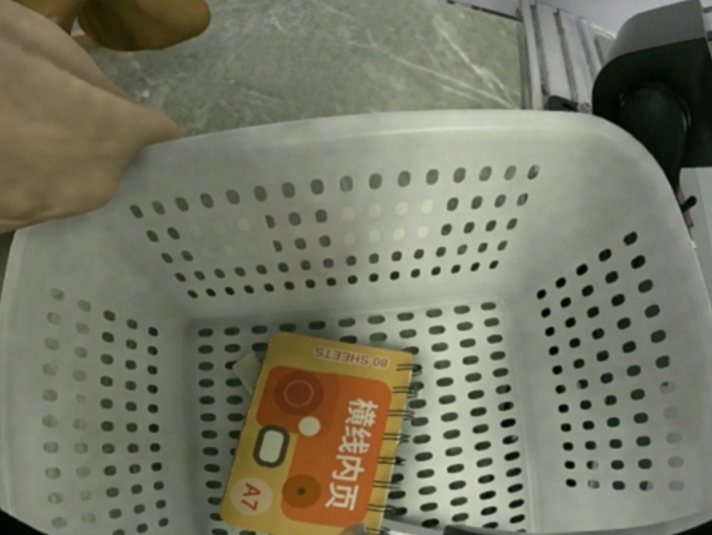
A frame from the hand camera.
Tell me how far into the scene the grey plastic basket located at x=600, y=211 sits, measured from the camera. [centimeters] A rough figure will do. 14 centimeters.
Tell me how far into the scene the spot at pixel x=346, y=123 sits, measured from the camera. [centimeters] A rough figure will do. 12 centimeters.
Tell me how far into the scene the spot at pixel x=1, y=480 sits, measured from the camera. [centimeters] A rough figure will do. 8 centimeters.
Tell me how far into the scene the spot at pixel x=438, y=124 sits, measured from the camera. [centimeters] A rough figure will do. 12 centimeters.
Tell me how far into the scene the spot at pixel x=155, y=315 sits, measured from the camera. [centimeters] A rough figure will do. 18 centimeters.
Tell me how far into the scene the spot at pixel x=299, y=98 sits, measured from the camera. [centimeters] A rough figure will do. 27 centimeters.
